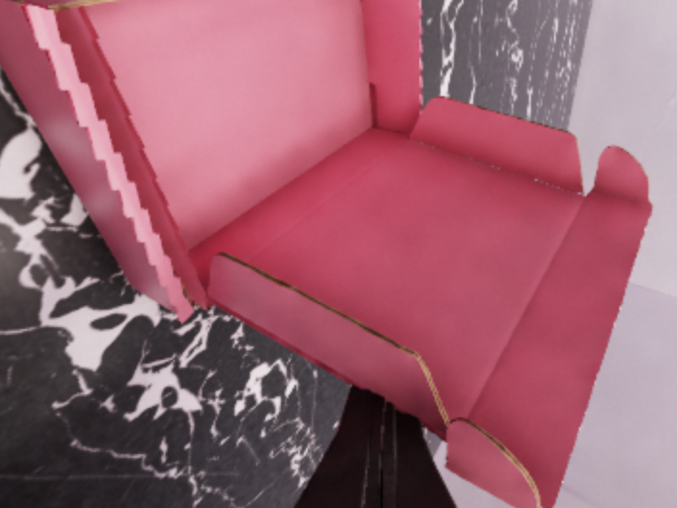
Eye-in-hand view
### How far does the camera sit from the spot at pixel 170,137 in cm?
about 14.1 centimetres

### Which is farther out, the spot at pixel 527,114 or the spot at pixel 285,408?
the spot at pixel 527,114

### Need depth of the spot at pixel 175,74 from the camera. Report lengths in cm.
about 13.6 centimetres

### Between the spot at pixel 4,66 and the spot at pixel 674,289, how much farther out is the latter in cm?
about 58.5 centimetres

